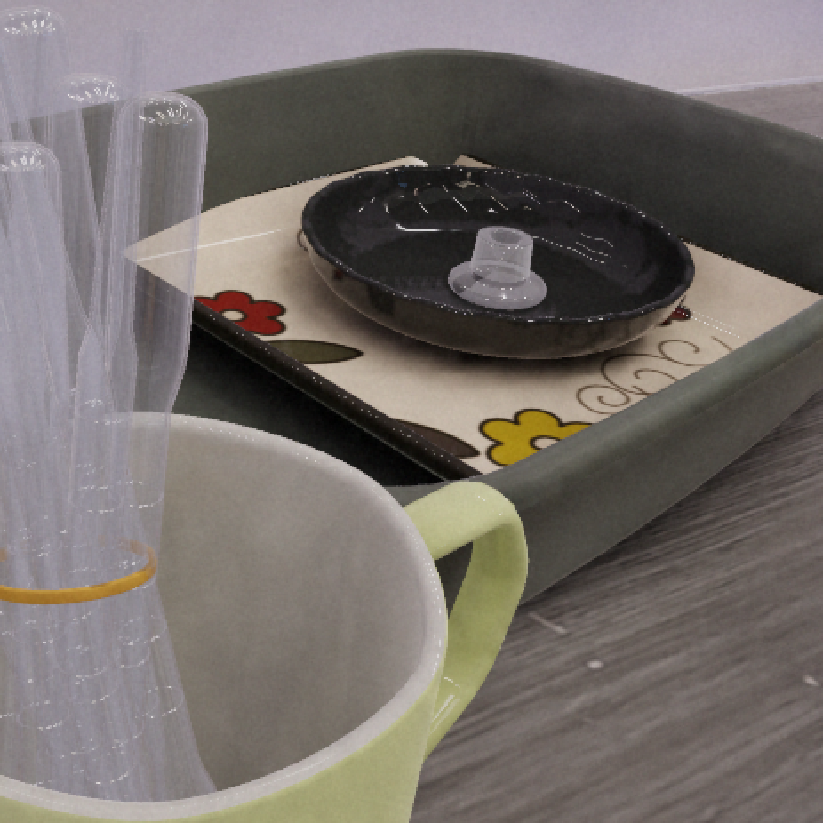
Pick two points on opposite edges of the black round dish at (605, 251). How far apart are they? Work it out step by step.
True span ~ 14.5 cm
Opposite edges: (302, 228), (683, 295)
Apparent span = sqrt((683 - 302)**2 + (295 - 228)**2) = 387 px
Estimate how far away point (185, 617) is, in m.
0.21
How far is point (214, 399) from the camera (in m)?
0.41
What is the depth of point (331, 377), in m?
0.41
